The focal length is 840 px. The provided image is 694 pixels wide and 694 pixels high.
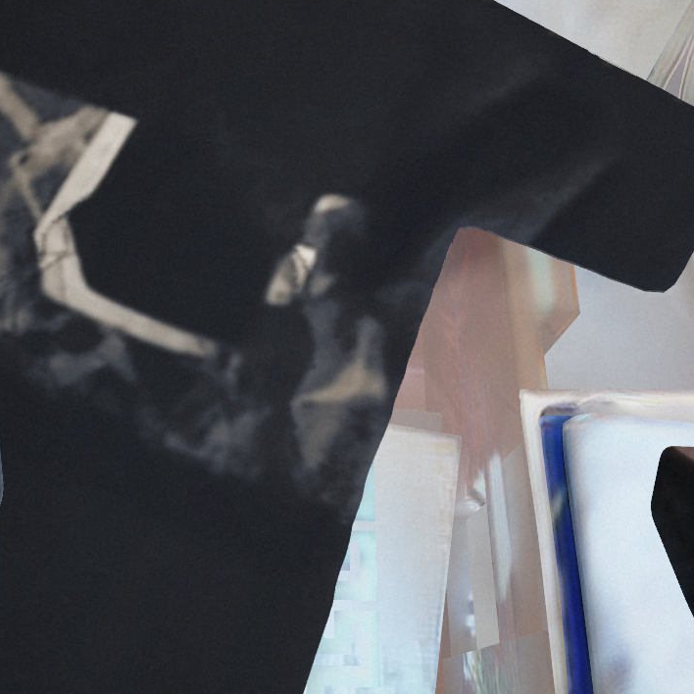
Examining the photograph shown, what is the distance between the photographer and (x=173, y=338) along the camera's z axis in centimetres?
41.9

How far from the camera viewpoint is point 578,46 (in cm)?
53.1

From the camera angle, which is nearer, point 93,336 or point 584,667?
point 584,667

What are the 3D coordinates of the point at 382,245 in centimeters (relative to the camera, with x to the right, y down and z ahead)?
(1.9, -5.5, 45.5)

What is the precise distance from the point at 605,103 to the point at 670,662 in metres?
0.32

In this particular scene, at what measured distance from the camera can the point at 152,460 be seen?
0.39m

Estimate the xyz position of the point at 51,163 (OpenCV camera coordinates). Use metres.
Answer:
(-0.165, -0.103, 0.451)

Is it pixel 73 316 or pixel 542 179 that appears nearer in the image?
pixel 73 316

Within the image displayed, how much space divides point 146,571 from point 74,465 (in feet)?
0.20

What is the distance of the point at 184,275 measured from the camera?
434 millimetres

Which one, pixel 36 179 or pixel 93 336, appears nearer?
pixel 93 336

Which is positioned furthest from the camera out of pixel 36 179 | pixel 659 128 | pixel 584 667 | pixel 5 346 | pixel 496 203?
pixel 659 128

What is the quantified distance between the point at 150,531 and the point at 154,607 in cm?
3.3

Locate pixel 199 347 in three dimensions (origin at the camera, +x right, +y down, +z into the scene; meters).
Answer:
(-0.075, 0.000, 0.418)

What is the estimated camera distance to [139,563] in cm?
37.3

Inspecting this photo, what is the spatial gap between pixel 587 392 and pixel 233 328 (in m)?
0.18

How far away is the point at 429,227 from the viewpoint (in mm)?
463

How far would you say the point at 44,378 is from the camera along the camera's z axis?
0.40 m

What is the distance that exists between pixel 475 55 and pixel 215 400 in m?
0.27

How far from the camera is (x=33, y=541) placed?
371mm

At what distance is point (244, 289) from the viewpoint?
435 mm

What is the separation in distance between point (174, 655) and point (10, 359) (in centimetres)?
16.3

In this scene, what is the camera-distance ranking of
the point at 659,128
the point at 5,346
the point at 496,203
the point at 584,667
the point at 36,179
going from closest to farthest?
1. the point at 584,667
2. the point at 5,346
3. the point at 36,179
4. the point at 496,203
5. the point at 659,128
